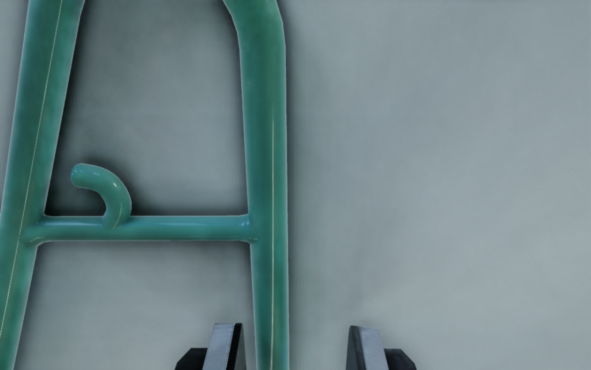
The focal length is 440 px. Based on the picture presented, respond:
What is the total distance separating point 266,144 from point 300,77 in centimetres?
1.6

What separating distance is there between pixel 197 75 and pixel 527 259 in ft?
0.292

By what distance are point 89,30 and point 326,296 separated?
0.081m

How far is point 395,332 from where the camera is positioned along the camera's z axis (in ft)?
0.391

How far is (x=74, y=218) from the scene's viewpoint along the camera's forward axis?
3.87 inches

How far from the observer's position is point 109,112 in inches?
3.67

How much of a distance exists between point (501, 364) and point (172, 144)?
0.107m

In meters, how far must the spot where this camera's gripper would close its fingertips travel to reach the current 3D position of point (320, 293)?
0.015

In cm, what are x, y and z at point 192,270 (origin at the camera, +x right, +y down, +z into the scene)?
(-2.6, 2.1, 11.0)

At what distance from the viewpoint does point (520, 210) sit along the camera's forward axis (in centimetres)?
10.3

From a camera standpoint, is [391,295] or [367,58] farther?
[391,295]

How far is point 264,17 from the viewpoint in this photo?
0.253 ft

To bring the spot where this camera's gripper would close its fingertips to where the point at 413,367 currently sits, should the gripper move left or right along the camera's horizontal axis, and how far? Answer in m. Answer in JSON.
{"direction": "right", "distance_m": 0.025}

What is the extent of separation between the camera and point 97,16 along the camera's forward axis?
85mm

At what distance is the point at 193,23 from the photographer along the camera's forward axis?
0.086 m

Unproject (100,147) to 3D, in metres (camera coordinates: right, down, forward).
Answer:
(-0.043, -0.008, 0.097)

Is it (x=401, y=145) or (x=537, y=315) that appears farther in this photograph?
(x=537, y=315)

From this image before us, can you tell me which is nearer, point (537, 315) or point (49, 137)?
point (49, 137)

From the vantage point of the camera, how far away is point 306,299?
114 millimetres

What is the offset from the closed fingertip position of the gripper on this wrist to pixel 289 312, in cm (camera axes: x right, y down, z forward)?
(-0.1, -0.7, 0.8)

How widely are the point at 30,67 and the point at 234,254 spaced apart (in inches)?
2.27

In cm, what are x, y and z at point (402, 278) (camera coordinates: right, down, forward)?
(2.7, 2.3, 11.2)

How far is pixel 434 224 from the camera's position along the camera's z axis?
10.5cm

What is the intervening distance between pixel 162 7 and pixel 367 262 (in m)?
0.073
